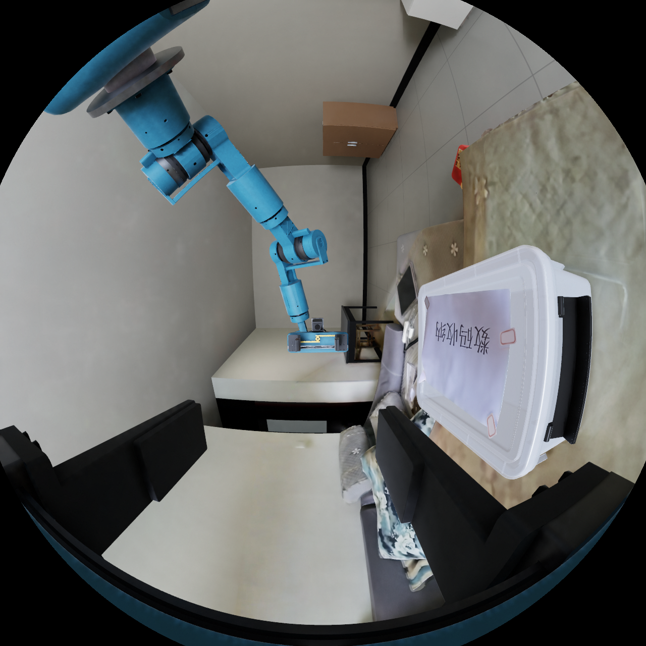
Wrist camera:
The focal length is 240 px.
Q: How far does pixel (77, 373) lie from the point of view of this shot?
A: 102.3 cm.
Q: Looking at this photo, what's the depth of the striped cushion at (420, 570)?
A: 72.5 cm.
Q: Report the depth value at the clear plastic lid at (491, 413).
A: 20.3 cm.
